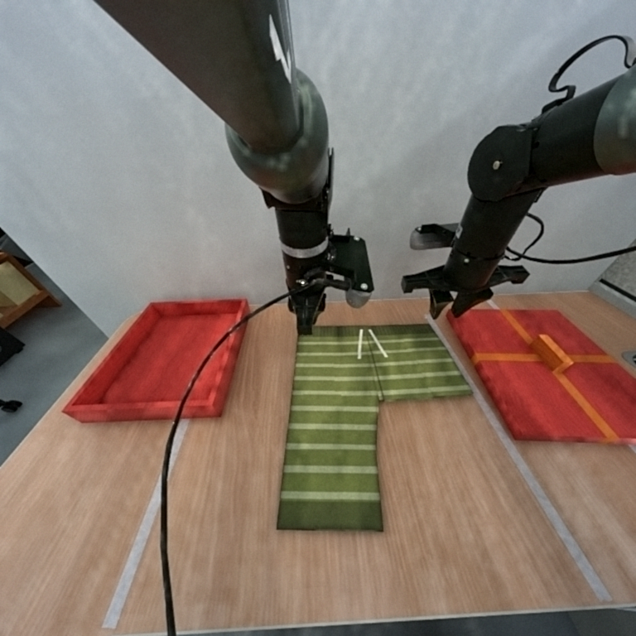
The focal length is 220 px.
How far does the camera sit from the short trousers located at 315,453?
29.0 centimetres
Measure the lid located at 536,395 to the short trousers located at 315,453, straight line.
32.8 centimetres
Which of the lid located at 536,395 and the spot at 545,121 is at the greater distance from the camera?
the lid located at 536,395
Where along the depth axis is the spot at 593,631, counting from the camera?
58.2 centimetres
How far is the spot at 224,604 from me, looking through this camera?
20.6 centimetres
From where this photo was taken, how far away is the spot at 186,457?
29.5 centimetres
